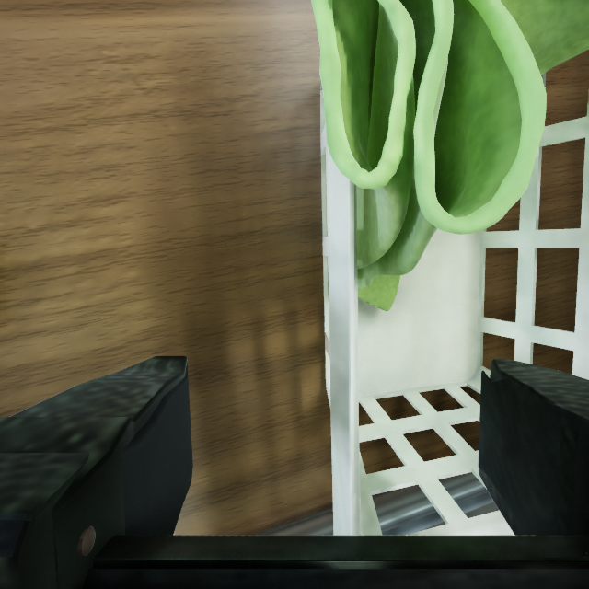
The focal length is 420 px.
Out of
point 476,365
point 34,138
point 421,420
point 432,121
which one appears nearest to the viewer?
point 432,121

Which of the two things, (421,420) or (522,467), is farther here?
(421,420)

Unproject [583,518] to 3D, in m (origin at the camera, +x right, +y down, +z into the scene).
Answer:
(0.035, 0.027, 0.050)

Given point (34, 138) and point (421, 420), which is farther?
point (421, 420)

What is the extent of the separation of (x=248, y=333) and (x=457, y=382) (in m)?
0.080

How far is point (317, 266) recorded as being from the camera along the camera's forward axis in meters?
0.136

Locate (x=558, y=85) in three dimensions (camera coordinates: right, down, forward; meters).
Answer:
(0.097, -0.077, 0.154)

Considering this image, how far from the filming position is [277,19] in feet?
0.406

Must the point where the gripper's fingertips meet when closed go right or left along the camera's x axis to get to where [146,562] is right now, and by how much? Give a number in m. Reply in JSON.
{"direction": "left", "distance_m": 0.023}

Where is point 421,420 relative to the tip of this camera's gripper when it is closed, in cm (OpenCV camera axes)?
(3.2, 1.4, 5.0)

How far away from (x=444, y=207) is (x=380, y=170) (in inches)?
1.02

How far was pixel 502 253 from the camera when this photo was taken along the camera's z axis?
155 mm

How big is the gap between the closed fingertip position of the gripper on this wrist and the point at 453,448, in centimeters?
5.6

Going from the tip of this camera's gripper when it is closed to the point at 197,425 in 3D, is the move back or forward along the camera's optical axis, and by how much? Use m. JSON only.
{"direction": "forward", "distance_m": 0.048}

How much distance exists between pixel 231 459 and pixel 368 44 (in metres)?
0.120

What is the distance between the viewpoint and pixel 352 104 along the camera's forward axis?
2.28 inches

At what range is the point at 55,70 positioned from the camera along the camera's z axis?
109 mm

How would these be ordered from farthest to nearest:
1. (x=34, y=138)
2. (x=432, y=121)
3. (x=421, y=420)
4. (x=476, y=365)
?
(x=476, y=365) > (x=421, y=420) > (x=34, y=138) > (x=432, y=121)

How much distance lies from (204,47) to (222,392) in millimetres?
102

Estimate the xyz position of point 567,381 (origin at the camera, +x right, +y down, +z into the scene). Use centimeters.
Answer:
(4.3, 1.4, 6.5)

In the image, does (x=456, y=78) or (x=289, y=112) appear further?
(x=289, y=112)

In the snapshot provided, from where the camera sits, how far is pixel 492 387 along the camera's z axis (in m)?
0.074

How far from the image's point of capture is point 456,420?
0.432ft

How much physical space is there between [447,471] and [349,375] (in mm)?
61

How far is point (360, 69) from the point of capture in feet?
0.201

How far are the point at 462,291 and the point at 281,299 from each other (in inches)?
2.63

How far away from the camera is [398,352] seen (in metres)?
0.145
